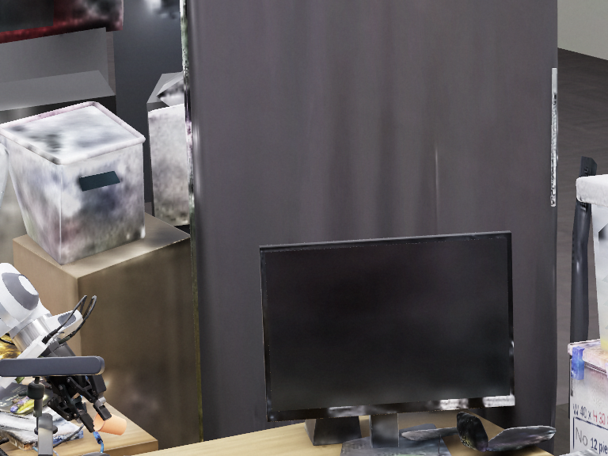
* **Euclidean distance point [503, 14] to the black monitor at [416, 328]:** 0.71 m
* **Euclidean distance point [333, 328] to point [539, 205]:** 0.54 m
* **Euclidean distance point [597, 218] to point [265, 434]:** 0.84 m
* **Euclidean distance point [453, 171] to point [451, 82]:** 0.20 m
* **camera depth of the black monitor at [416, 328]:** 4.39 m
* **depth of point [597, 218]:** 4.41 m
* **lens-to-point [539, 205] distance:** 4.60 m
* **point [451, 82] z-depth:** 4.86 m
